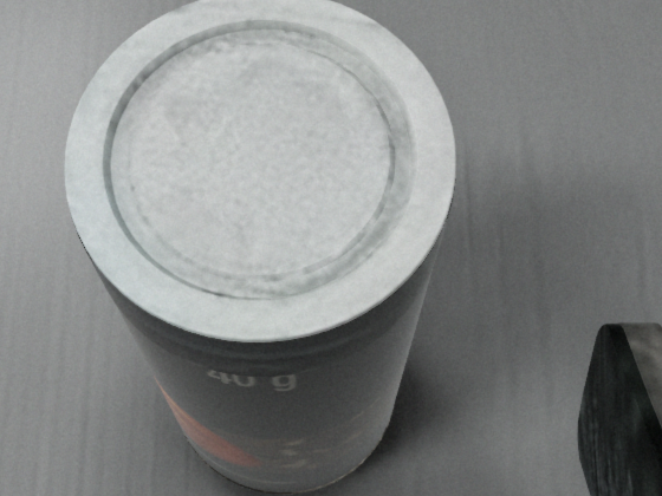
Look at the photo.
The camera sees the surface at (x=363, y=76) at a depth of 11 cm.
The camera is separated from the small black spice shaker seen at (x=326, y=413) by 13 cm.
The distance from the camera to the surface at (x=268, y=53) is 11 cm.
The 3D distance between the surface at (x=268, y=53) and the small black spice shaker seen at (x=326, y=413) comes to 5 cm.
From the camera's viewpoint, the closer of the surface at (x=261, y=445) and the surface at (x=192, y=376) is the surface at (x=192, y=376).
Compared with the surface at (x=267, y=171), the surface at (x=581, y=278) is farther from the lens by 9 cm.
